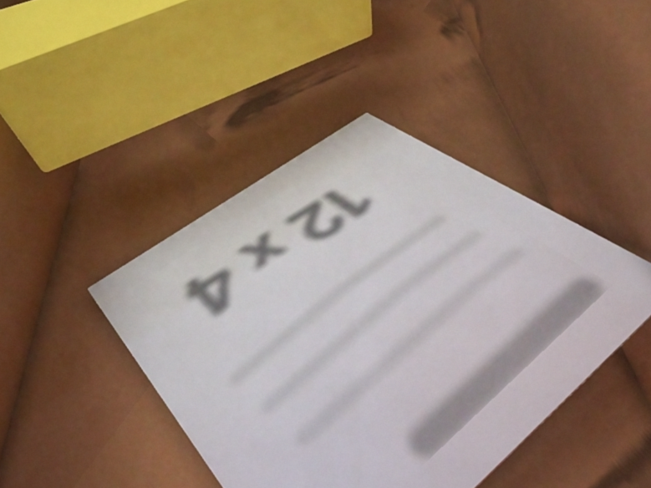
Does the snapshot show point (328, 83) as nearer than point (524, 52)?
No

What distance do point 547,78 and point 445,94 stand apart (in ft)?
0.250

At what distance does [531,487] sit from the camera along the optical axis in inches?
6.49

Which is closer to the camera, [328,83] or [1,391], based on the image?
[1,391]

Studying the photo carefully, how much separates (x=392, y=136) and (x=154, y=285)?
0.121 metres

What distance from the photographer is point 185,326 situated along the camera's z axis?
0.199 meters

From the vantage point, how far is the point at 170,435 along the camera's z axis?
0.634ft

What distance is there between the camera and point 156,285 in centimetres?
21.7

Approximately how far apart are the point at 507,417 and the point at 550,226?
0.067m

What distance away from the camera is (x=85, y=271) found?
0.245 m

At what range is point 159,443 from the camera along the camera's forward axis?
0.192m

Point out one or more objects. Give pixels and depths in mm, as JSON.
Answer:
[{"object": "white paper", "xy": [343, 282], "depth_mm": 188}]

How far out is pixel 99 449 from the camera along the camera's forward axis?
0.638 ft

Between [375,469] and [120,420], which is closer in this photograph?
[375,469]

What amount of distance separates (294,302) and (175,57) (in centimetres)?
10.7

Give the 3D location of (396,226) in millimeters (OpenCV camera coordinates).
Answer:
(26, -7, 201)

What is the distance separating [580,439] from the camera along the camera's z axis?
0.560ft

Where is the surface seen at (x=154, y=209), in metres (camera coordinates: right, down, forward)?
(-0.083, -0.017, 0.261)
